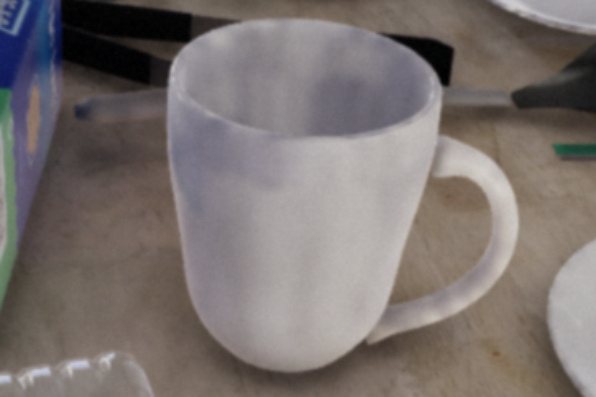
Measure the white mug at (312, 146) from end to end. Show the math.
True size ≈ 13.0 cm
Edge pixels: (263, 19), (387, 336)
Apparent size = sqrt((387 - 263)^2 + (336 - 19)^2) = 340 px
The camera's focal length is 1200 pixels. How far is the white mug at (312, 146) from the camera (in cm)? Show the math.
Distance from the camera = focal length * true size / apparent size = 1200 * 13.0 / 340 = 45.9 cm
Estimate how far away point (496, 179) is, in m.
0.428
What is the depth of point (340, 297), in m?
0.420
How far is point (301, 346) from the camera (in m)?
0.428
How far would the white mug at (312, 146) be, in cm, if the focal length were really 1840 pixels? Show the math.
Distance from the camera = focal length * true size / apparent size = 1840 * 13.0 / 340 = 70.4 cm
